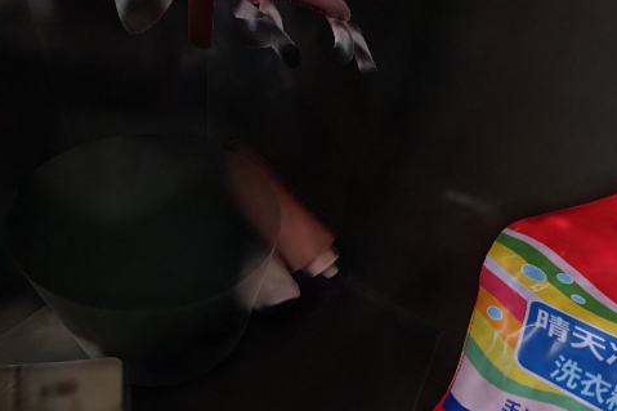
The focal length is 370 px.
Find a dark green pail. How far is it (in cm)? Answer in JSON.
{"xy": [138, 229], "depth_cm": 29.3}
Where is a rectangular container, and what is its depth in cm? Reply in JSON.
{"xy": [94, 398], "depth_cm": 29.1}
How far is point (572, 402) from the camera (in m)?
0.333
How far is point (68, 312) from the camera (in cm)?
27.0
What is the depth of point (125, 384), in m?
0.311
